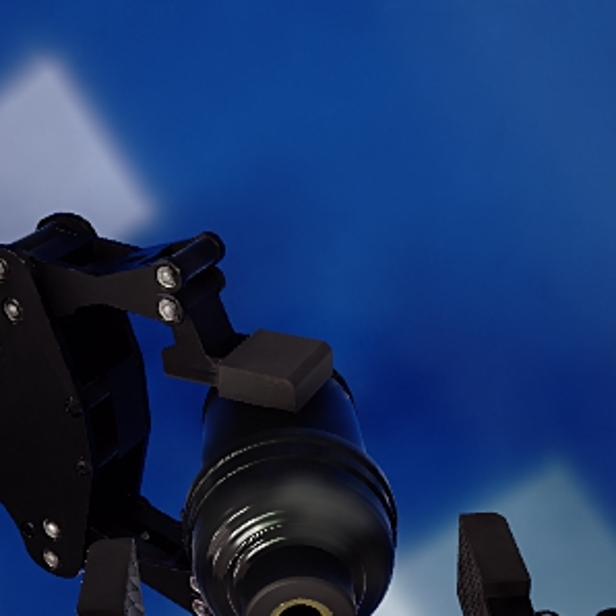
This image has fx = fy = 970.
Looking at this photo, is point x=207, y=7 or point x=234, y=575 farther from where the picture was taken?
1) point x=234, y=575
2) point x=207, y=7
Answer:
2
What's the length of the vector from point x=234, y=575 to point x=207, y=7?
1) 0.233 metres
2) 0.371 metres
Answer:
1
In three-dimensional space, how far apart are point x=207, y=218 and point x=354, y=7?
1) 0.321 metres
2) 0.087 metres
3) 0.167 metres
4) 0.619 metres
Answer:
2
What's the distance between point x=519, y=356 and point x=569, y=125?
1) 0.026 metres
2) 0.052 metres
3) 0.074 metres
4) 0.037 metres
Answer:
3
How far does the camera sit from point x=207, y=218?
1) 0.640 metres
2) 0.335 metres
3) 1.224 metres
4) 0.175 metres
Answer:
2
